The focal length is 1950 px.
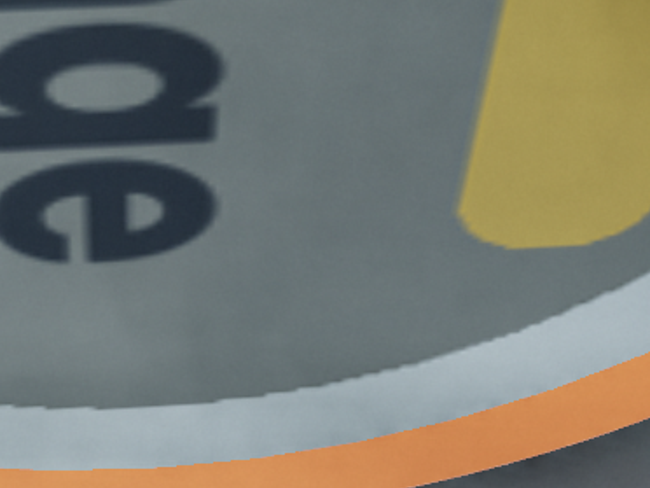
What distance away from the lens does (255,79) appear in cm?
8.8

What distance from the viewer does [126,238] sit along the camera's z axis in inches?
3.78

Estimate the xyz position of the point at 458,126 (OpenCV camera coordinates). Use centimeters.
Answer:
(0.6, -0.5, 9.2)

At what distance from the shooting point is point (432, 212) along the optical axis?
0.097m

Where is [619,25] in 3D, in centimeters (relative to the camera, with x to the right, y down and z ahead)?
(1.3, -1.0, 8.8)

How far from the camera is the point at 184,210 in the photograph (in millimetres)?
95

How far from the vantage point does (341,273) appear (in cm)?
10.1

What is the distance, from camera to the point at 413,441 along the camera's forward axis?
0.116m

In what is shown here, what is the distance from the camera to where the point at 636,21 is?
88 millimetres

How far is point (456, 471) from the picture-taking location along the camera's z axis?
0.119 metres

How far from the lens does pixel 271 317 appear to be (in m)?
0.103

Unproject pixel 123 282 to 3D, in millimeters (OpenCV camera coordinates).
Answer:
(-10, 2, 99)
